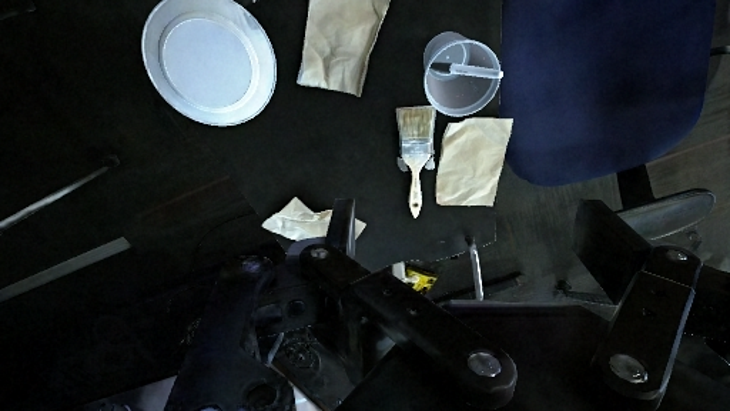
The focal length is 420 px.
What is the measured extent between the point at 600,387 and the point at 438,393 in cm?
2.9

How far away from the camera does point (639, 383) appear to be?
7.2 centimetres

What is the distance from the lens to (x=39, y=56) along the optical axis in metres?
1.29

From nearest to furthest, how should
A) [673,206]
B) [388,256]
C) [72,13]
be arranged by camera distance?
[388,256], [673,206], [72,13]

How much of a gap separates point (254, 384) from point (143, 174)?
1660mm

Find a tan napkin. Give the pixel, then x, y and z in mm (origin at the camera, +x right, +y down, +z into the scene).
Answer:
(334, 42), at (-43, -231, 586)

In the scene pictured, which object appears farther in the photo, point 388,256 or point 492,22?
point 388,256

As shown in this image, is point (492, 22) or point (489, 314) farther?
point (492, 22)

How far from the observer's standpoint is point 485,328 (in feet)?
0.31

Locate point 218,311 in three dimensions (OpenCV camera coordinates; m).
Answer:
(-0.034, 0.025, 0.097)

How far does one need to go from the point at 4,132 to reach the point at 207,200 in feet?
2.29

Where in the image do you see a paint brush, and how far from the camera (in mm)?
(411, 130), 650 mm

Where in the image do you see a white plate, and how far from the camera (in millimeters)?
(180, 37), 573 millimeters

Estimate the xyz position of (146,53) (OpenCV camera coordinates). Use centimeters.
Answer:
(-31.3, -21.7, 59.3)

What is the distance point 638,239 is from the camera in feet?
0.42

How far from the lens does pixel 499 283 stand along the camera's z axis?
1.79 m

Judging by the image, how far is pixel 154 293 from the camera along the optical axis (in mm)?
1834

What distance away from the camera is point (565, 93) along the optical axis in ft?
2.89

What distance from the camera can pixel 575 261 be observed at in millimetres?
1773

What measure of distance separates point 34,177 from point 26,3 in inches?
25.39
